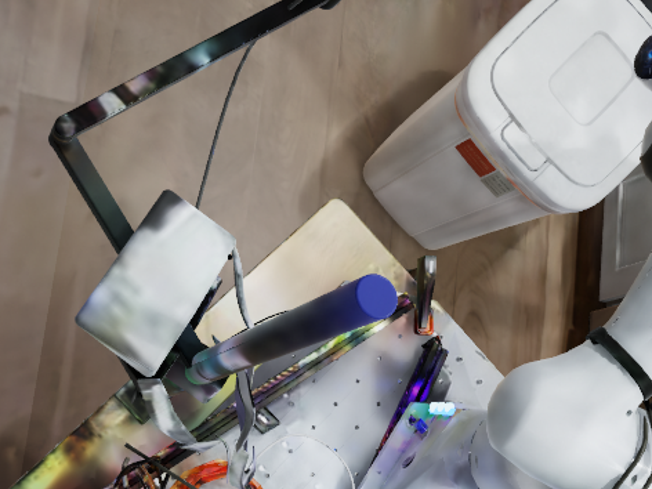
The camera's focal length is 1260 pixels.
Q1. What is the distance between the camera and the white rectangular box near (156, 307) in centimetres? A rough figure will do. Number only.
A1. 118

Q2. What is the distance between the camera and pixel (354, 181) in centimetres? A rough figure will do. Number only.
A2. 252

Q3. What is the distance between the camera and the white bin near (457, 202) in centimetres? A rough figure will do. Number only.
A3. 227

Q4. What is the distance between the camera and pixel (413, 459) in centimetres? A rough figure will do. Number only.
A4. 147

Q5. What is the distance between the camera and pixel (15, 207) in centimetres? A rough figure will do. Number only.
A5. 229

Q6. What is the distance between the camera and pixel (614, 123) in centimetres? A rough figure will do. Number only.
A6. 206

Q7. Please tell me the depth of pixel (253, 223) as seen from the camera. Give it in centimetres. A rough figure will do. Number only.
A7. 244

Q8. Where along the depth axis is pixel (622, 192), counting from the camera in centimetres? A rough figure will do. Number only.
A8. 253

